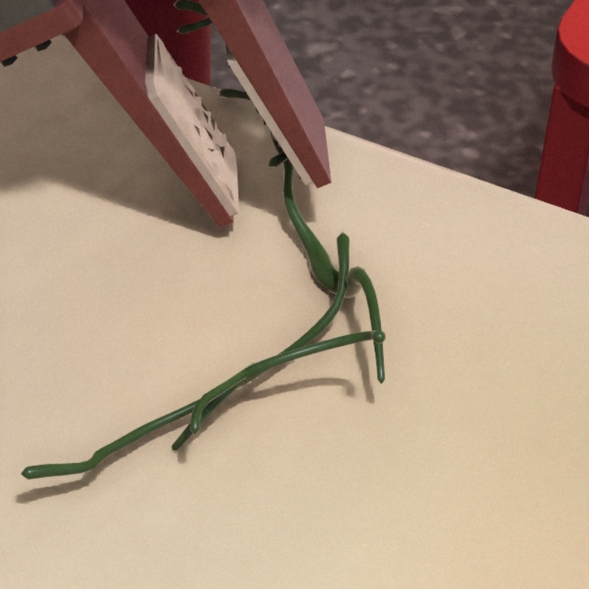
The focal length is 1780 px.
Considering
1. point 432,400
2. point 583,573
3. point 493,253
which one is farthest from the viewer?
point 493,253

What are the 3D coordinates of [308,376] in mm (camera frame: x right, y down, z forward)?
(3, 17, 375)

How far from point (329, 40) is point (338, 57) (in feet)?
0.101

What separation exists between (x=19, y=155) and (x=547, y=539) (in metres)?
0.161

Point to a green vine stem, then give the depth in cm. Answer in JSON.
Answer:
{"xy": [358, 277], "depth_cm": 37.6}

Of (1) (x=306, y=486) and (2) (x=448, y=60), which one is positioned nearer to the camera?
(1) (x=306, y=486)

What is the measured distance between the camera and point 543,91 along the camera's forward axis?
1.770 metres

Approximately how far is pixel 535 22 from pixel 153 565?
158.0 centimetres

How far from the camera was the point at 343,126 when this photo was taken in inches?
67.56

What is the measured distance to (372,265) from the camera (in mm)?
402

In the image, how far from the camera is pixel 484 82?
5.829 ft

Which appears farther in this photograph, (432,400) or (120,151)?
(120,151)

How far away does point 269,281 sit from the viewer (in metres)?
0.396

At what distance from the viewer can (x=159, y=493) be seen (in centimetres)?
35.1

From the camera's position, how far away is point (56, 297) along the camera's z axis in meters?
0.390

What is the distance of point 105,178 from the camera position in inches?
16.53

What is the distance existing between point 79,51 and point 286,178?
0.064m

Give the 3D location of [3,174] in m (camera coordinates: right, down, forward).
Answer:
(-0.069, -0.028, 0.419)
